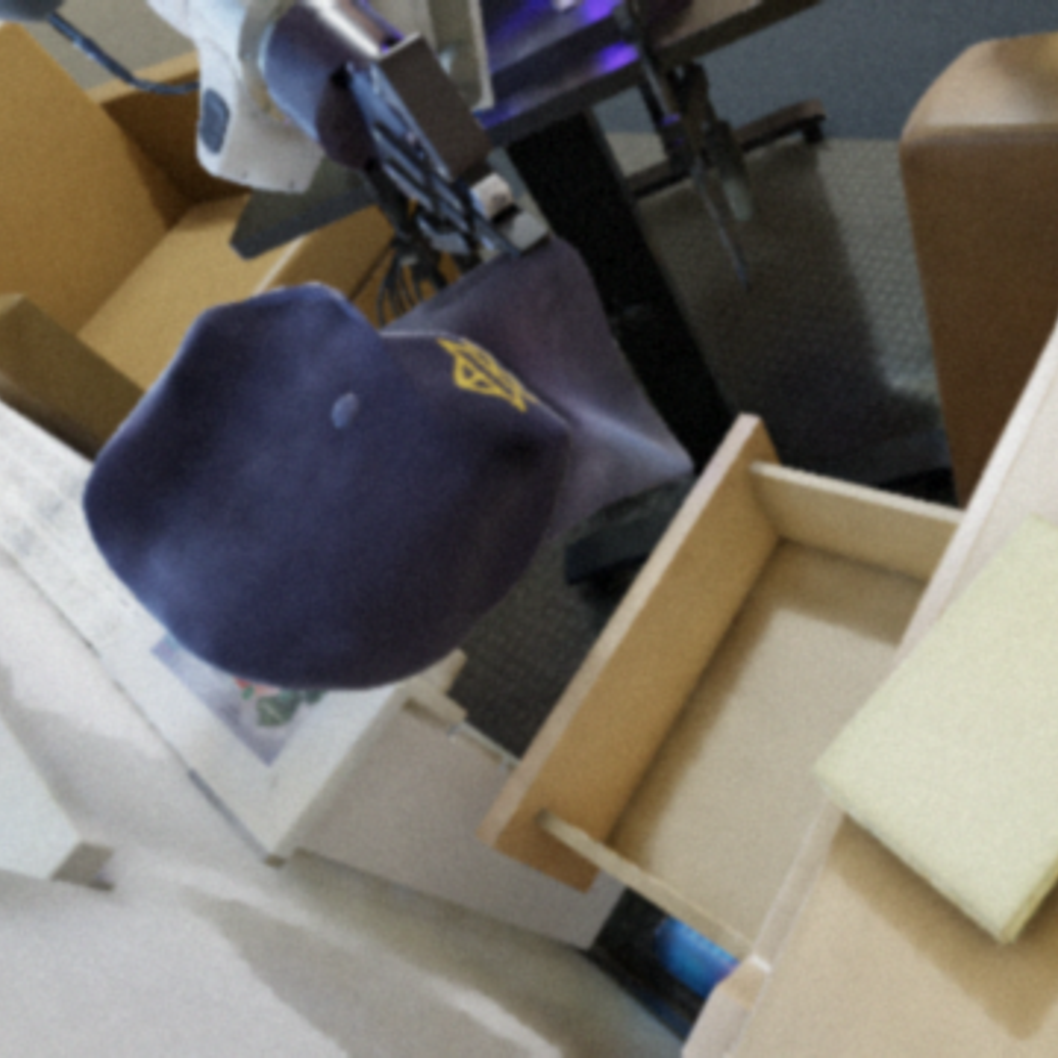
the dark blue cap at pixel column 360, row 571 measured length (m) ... 0.243
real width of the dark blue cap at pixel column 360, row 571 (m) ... 0.171
